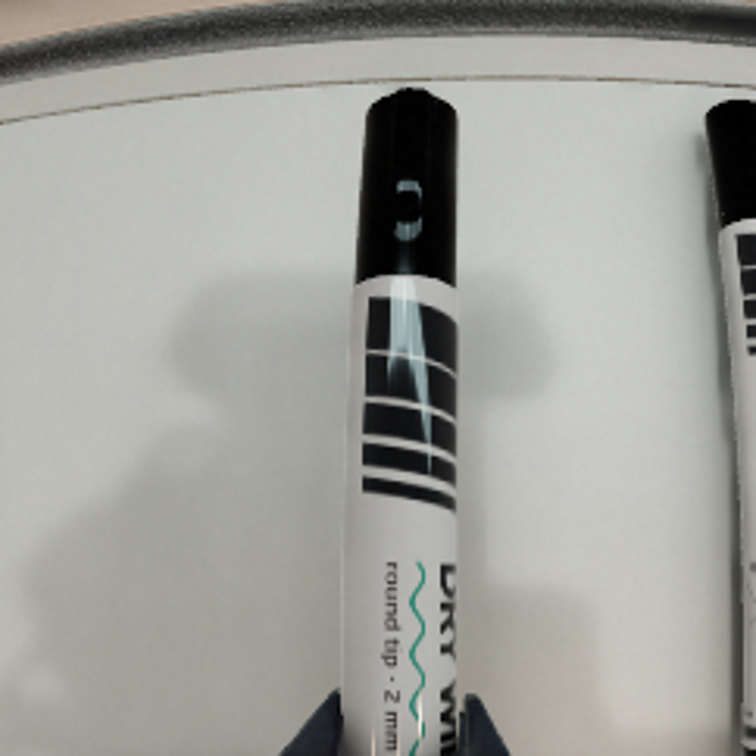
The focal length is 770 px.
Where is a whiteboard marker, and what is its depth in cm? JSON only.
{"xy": [379, 735], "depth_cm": 8.8}
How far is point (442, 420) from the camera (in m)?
0.101
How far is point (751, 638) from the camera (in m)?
0.135
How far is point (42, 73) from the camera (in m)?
0.185
